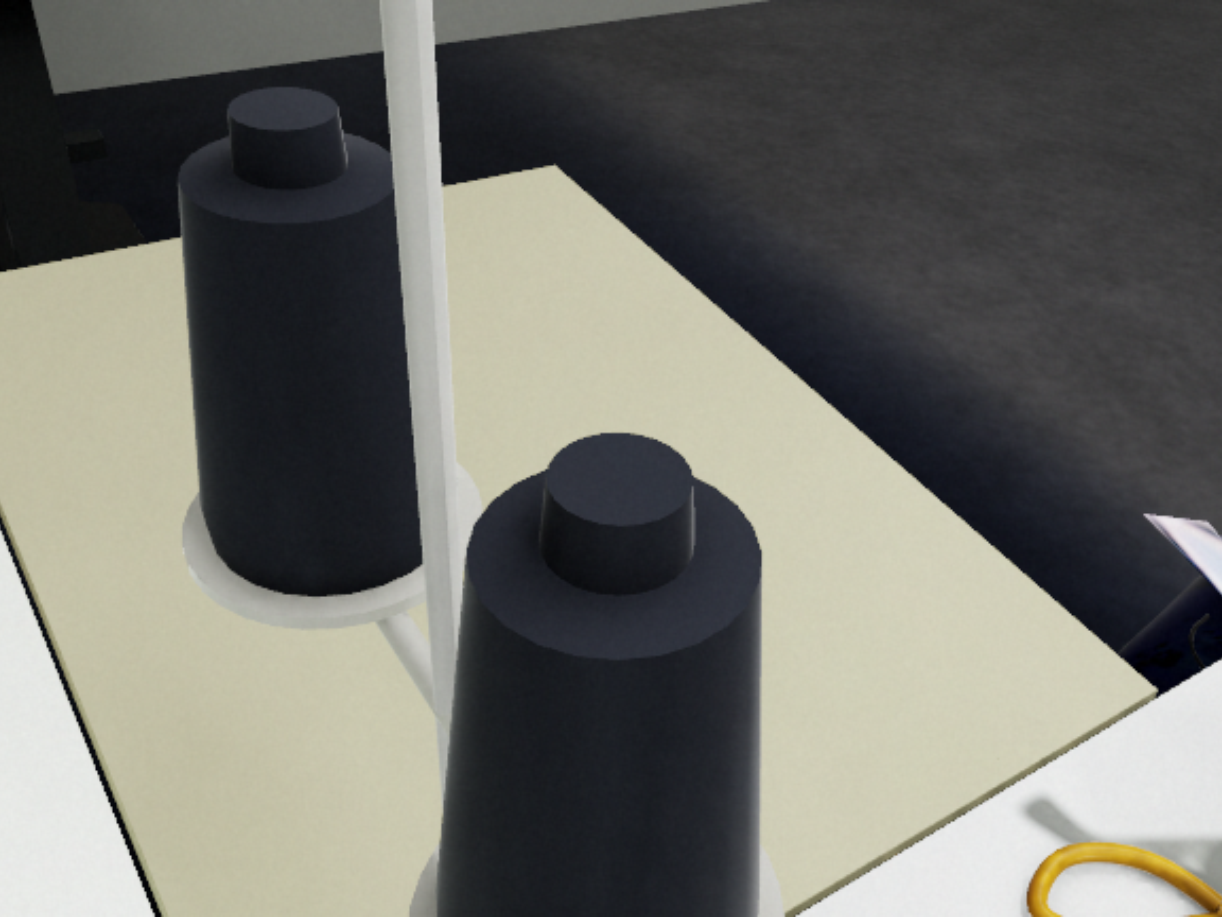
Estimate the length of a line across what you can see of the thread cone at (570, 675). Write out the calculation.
True span ≈ 4.9 cm
Opposite edges: (454, 675), (761, 675)
Apparent span = 761 - 454 = 307 px
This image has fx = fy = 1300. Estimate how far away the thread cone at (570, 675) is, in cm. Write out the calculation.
Distance from the camera = focal length * true span / apparent span = 1300 * 4.9 / 307 = 20.7 cm
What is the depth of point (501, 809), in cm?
20.8
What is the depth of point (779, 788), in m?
0.64
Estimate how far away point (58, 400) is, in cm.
80.1
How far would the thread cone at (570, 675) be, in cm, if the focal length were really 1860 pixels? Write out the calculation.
Distance from the camera = focal length * true span / apparent span = 1860 * 4.9 / 307 = 29.7 cm
